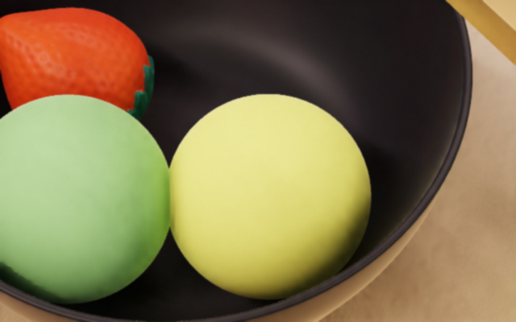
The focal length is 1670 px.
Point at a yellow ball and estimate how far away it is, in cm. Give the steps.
Position in the image: (273, 208)
Edges: (270, 94), (270, 299)
Apparent size = 299 − 94 = 205 px
True size ≈ 5.9 cm
Depth = focal length × true size ÷ apparent size = 1670 × 5.9 ÷ 205 = 48.1 cm
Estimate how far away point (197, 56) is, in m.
0.552
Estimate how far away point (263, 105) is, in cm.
47.4
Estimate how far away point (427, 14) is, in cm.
50.1
